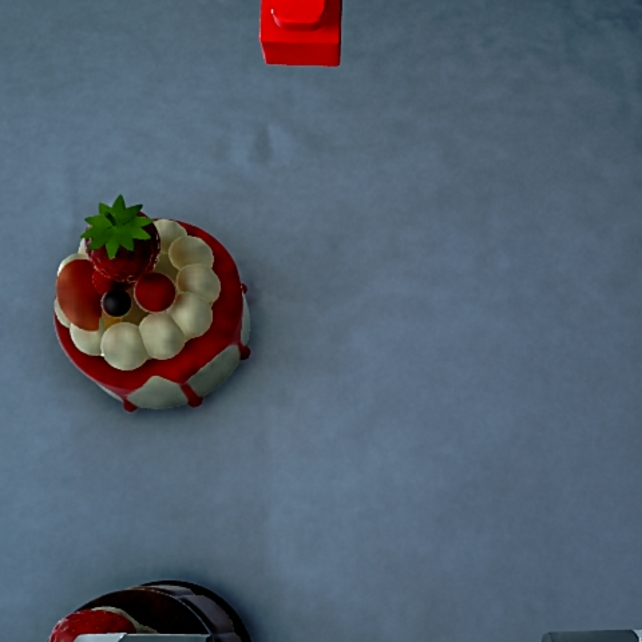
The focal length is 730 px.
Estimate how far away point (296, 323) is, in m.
0.283
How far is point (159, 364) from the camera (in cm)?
24.2
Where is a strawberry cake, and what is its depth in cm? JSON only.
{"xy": [154, 289], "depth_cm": 23.2}
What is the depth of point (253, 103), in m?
0.326
